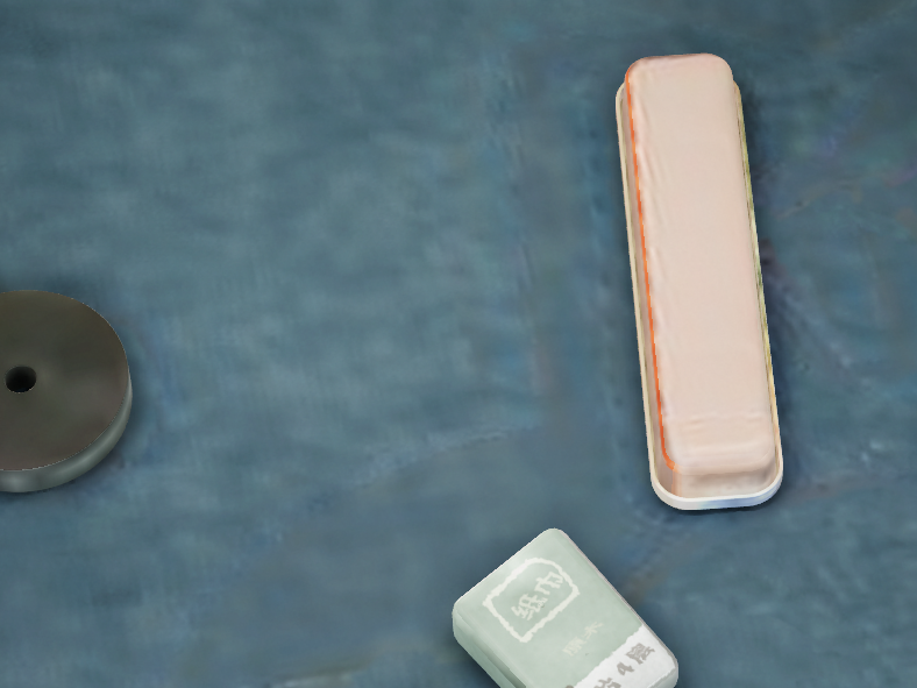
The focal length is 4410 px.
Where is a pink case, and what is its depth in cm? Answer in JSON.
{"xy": [696, 395], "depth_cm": 166.0}
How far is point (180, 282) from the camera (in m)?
1.720
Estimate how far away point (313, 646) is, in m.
1.633
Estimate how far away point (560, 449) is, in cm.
167.9
